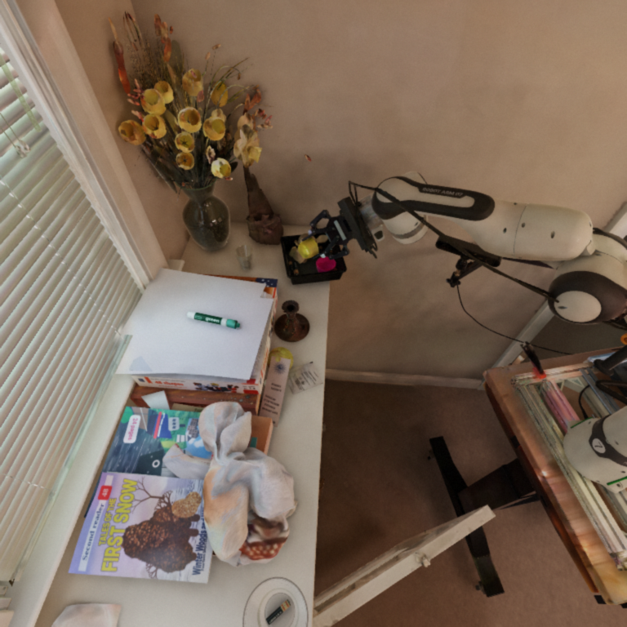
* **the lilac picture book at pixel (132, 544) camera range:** 59 centimeters
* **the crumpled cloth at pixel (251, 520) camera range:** 61 centimeters
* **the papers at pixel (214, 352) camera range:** 75 centimeters
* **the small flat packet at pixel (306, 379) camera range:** 85 centimeters
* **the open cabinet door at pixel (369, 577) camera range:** 91 centimeters
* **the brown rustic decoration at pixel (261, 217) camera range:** 105 centimeters
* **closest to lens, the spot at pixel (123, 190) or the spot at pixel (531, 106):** The spot at pixel (123, 190)
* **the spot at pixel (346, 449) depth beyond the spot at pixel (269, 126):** 110 centimeters
